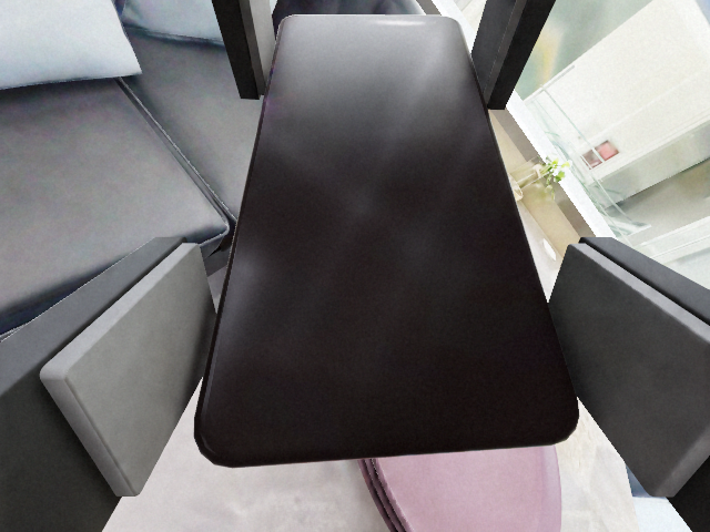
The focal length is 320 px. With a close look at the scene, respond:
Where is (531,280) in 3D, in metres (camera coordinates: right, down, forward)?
(0.041, 0.003, 0.075)

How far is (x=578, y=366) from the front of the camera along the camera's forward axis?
0.065 meters

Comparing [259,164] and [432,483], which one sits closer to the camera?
[259,164]

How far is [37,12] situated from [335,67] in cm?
63.5

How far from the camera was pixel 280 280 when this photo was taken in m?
0.074

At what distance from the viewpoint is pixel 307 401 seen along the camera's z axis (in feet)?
0.201

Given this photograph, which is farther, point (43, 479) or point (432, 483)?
point (432, 483)

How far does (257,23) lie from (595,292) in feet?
0.386

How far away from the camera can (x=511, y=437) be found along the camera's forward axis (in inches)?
2.34

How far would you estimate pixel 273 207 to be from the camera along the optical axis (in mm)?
84

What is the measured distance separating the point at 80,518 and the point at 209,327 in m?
0.036

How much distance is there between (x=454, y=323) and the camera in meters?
0.070

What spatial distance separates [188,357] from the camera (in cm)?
6.4

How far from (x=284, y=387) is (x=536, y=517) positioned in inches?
17.01

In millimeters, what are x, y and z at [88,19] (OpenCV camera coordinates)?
(-432, -400, 524)

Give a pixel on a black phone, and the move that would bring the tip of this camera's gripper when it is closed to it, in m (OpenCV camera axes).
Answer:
(379, 188), offset (0.001, -0.028, 0.013)

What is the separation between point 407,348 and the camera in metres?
0.067

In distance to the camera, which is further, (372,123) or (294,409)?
(372,123)
